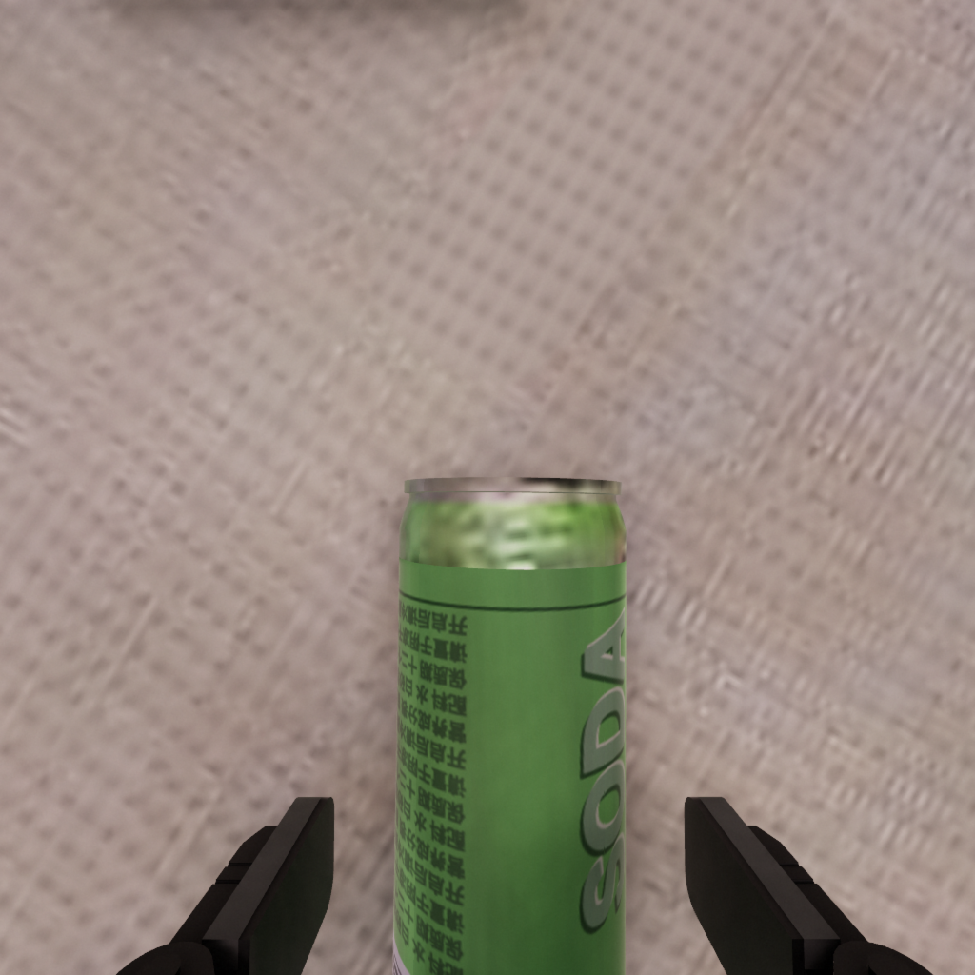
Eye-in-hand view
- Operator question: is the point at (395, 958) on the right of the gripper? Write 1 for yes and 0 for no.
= 0
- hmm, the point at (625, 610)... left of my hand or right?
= right
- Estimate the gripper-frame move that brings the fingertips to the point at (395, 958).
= left 2.5 cm, down 3.1 cm, forward 0.7 cm
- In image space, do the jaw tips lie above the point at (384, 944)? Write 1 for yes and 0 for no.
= 1
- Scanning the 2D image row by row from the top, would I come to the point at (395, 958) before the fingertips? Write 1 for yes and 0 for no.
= 0
